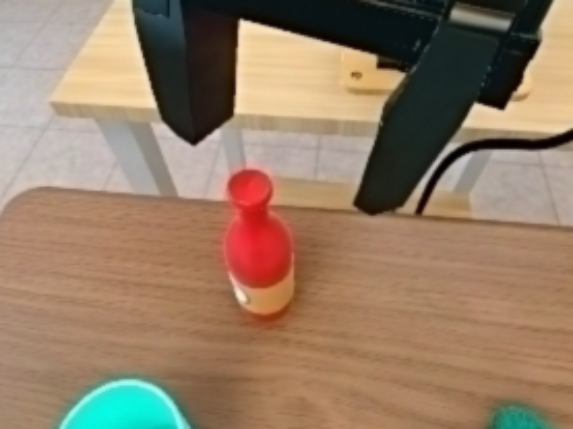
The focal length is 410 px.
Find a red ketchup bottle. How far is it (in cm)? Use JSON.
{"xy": [251, 253], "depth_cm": 17.2}
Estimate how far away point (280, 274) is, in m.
0.18
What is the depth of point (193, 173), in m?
1.21
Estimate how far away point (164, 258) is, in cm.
26.0
